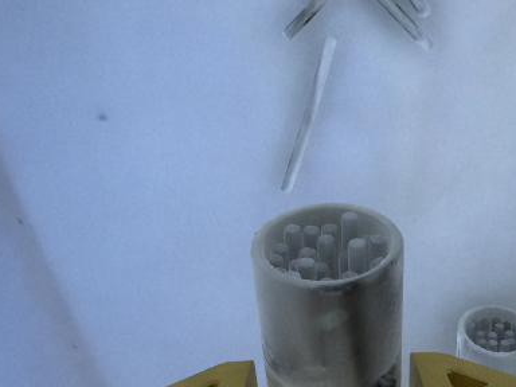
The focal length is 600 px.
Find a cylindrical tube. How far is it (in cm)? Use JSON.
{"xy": [316, 300], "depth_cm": 7.2}
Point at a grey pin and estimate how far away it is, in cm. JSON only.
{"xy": [303, 22], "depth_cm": 12.3}
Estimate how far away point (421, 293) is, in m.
0.17
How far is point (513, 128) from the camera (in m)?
0.15
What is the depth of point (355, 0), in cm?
12.6
